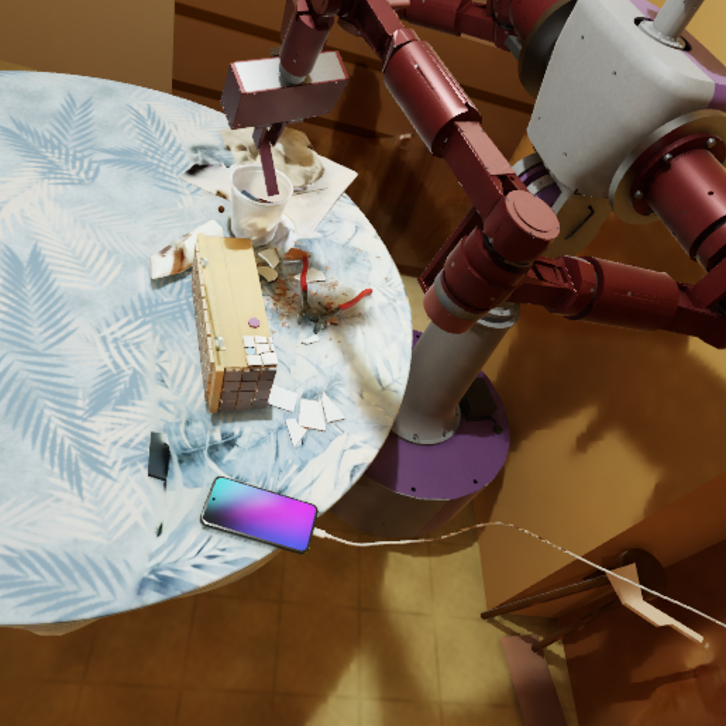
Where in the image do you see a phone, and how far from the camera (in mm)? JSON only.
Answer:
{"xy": [284, 530], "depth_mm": 781}

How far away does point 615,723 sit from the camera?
134.7 centimetres

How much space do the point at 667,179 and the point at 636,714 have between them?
1.18 m

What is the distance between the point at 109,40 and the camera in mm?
2405

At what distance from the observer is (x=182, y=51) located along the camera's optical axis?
5.499 ft

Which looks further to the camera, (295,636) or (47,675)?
(295,636)

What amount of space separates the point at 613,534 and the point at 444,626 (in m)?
0.58

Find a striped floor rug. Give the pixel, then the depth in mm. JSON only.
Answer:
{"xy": [537, 698], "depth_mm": 1453}

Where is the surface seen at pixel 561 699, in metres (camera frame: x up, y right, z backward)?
(-0.893, 0.526, -1.490)

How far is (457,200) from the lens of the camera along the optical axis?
211.2cm

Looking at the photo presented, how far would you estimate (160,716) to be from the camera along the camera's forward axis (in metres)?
1.21

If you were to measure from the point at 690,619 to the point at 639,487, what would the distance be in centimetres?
35.1

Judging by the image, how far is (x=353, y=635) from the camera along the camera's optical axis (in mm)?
1435

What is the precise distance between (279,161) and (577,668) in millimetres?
1488

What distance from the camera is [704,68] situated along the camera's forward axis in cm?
81.0

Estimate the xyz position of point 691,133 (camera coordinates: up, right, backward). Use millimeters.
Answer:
(299, 429, -781)

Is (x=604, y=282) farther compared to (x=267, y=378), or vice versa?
(x=267, y=378)

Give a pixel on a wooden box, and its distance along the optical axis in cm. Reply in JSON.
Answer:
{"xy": [241, 367], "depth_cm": 81.5}

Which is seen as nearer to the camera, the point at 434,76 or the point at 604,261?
the point at 434,76

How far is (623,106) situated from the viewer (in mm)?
818
